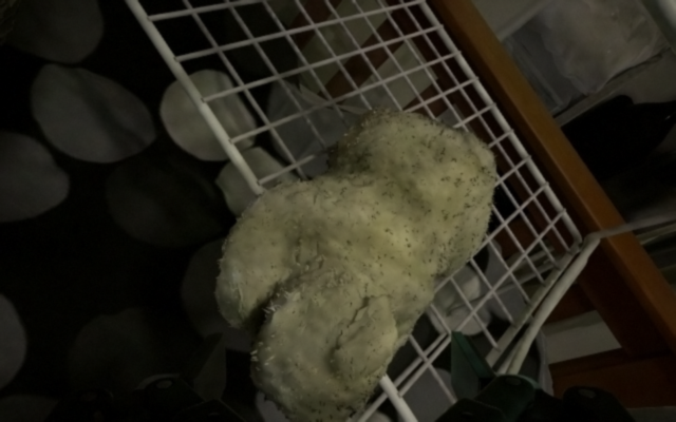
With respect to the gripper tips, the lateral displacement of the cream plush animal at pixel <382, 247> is 1.8 centimetres right.
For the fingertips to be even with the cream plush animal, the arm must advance 0.8 centimetres.
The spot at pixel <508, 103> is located 41.5 centimetres from the end effector's fingertips.
